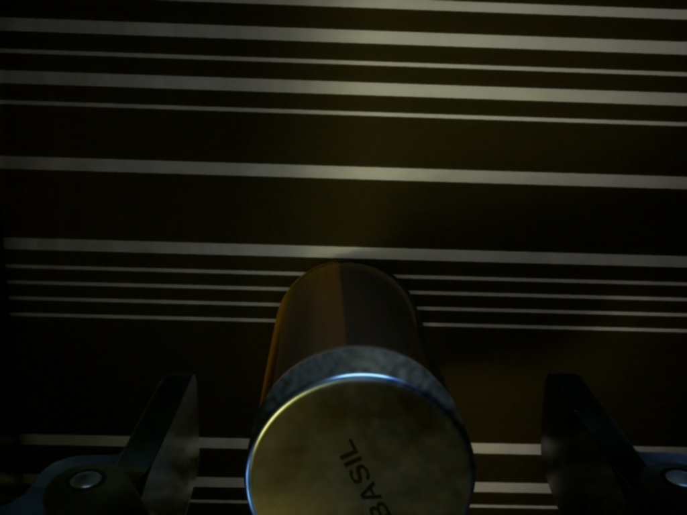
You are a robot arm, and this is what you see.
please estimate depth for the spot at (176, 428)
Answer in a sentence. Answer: The distance from the camera to the spot at (176, 428) is 5.2 inches.
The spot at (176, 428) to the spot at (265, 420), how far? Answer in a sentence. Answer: The direct distance between the spot at (176, 428) and the spot at (265, 420) works out to 0.7 inches.
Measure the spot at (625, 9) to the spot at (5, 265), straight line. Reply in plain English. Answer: Straight-line distance, the spot at (625, 9) to the spot at (5, 265): 7.7 inches.
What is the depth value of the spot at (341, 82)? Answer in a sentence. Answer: In camera coordinates, the spot at (341, 82) has a depth of 8.4 inches.
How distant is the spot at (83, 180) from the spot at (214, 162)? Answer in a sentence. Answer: A straight line from the spot at (214, 162) to the spot at (83, 180) would be 1.5 inches long.
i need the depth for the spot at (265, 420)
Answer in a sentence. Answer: Relative to the camera, the spot at (265, 420) sits at a depth of 5.5 inches.
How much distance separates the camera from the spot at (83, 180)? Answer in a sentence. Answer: The distance between the lens and the spot at (83, 180) is 8.6 inches.
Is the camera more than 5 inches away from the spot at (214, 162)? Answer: yes
